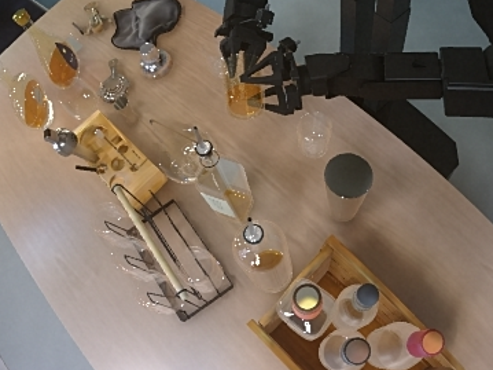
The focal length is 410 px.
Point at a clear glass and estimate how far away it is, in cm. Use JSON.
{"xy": [202, 268], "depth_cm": 65.8}
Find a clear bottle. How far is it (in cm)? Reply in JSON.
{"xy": [224, 172], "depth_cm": 65.4}
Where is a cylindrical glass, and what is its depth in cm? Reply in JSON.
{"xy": [249, 105], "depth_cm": 69.8}
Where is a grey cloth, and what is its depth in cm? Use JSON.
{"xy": [151, 11], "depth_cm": 107.2}
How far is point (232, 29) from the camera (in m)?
0.707
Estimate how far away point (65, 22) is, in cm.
120.3
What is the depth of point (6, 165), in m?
1.075
